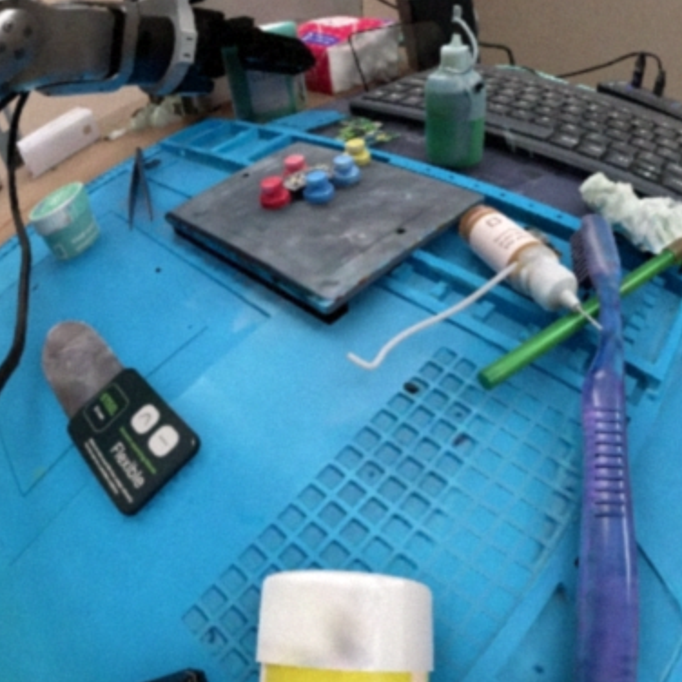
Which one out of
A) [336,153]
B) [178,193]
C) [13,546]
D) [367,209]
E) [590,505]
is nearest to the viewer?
[590,505]

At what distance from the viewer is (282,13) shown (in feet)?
1.22

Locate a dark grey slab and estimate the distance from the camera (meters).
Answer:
[392, 229], 0.175 meters

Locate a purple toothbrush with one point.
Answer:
[601,516]

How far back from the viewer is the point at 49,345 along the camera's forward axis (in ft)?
0.59

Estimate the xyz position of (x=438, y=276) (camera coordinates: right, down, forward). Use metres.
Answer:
(0.036, -0.025, 0.166)

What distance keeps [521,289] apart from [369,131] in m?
0.19

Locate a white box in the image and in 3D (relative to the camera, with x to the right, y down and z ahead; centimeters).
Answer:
(82, 133), at (-29.1, -22.8, 40.8)

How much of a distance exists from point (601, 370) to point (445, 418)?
47mm

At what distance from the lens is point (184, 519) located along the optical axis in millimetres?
118

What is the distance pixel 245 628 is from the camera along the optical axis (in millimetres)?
95

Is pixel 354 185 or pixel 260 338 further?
pixel 354 185

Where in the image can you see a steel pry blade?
[116, 432]

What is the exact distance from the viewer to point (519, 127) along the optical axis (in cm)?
23.9

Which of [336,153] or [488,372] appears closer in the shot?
[488,372]

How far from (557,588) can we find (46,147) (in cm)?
54.8

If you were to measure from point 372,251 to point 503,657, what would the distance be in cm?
13.9

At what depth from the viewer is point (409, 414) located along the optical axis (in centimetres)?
13.0

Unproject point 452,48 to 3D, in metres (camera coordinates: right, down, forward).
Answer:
(0.049, -0.149, 0.190)

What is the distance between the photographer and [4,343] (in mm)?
197

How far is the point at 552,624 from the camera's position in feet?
0.27

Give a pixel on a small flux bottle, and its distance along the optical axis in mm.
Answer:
(481, 231), 159 mm
